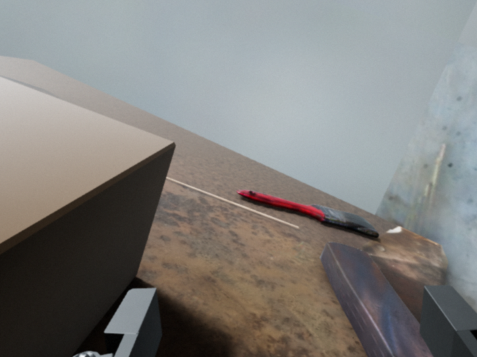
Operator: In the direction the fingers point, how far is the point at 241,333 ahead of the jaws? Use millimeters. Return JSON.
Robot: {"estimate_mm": 174}
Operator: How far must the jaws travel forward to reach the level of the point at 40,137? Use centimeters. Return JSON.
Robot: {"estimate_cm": 12.3}
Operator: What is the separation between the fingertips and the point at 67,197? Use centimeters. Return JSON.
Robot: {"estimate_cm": 10.7}
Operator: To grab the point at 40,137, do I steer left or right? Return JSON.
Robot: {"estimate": "left"}
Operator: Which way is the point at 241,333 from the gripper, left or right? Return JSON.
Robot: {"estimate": "left"}
